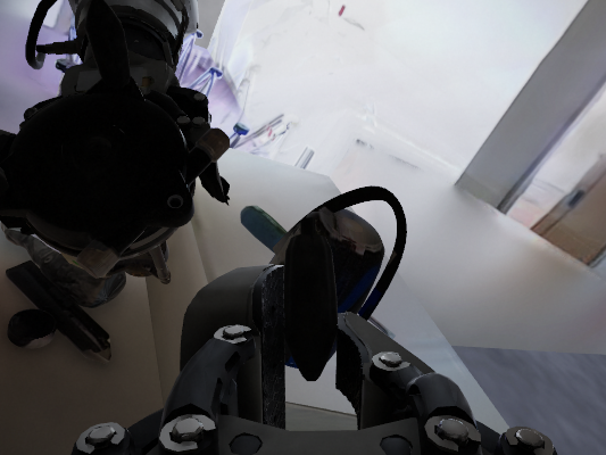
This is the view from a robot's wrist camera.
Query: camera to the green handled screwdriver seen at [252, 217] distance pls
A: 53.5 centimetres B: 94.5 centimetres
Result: A
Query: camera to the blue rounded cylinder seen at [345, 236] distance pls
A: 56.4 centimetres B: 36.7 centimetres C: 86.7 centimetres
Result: B
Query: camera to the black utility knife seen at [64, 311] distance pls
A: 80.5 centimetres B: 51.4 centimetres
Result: B
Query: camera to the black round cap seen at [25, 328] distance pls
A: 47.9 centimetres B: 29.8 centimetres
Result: A
